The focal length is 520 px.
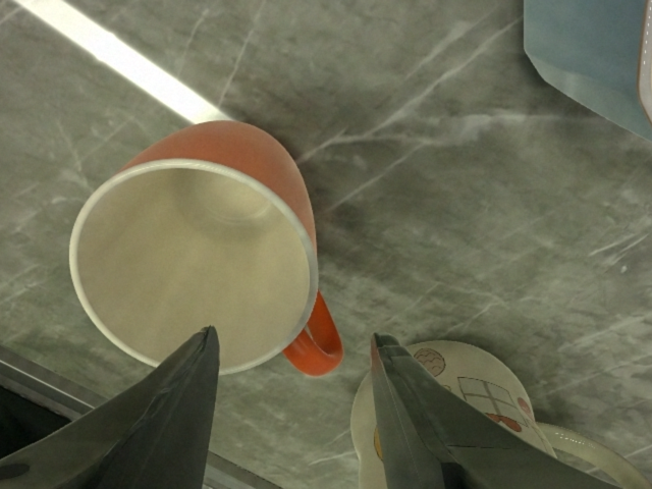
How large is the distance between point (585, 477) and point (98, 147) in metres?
0.25

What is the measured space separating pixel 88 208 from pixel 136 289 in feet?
0.18

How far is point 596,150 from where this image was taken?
10.28 inches

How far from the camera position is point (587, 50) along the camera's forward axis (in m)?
0.16

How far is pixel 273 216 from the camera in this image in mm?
262

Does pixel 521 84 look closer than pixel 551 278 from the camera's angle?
Yes

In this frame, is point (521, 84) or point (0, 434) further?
point (0, 434)

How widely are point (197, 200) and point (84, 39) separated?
89mm

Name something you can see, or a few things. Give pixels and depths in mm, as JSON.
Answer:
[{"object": "orange cup", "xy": [176, 249], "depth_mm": 240}]

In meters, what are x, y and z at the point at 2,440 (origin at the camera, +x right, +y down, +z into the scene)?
(-0.189, 0.115, 0.294)

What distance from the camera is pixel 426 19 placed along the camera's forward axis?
232 millimetres

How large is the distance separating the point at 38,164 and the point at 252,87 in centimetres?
11.7

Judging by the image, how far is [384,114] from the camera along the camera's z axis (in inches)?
9.86

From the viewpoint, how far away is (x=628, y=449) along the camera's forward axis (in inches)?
13.85

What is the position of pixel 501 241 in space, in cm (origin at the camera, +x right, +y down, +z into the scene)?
(9.4, -0.1, 28.2)

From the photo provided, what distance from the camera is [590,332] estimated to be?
309 millimetres

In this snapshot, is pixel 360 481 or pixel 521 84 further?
pixel 360 481

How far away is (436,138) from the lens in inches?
10.08
